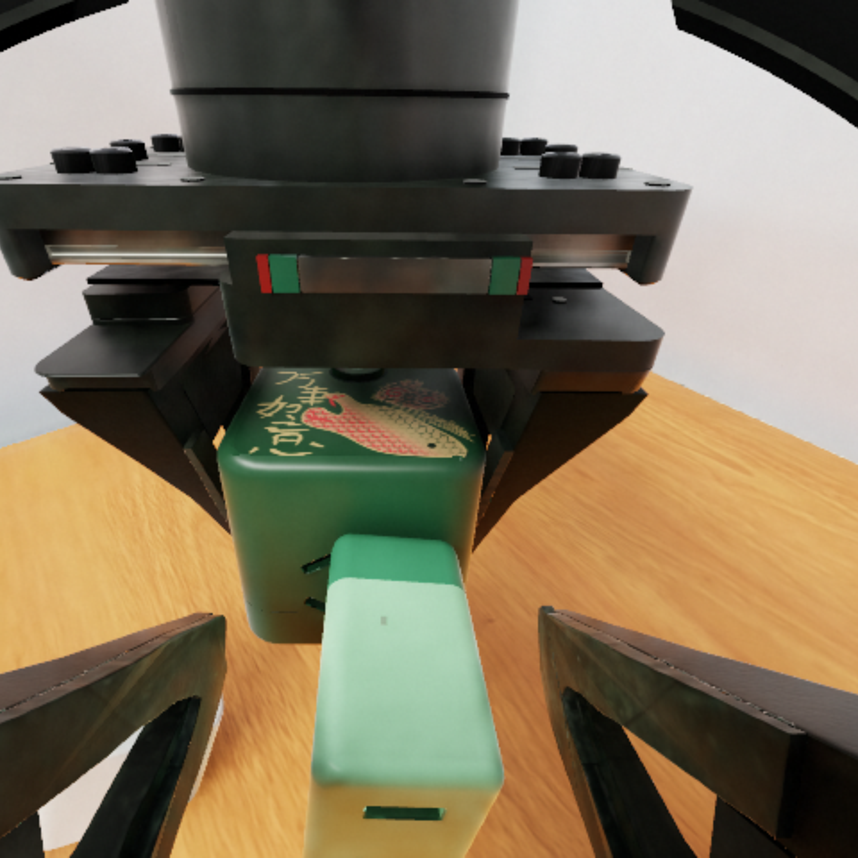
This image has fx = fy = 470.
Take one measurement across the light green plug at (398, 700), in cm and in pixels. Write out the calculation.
Physical size ≈ 2.6 cm
Edges: (318, 693), (491, 710)
Size in the image = √((491 − 318)² + (710 − 693)²) = 174 px
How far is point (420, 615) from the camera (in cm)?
8.2
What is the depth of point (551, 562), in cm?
24.8
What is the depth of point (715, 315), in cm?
36.8
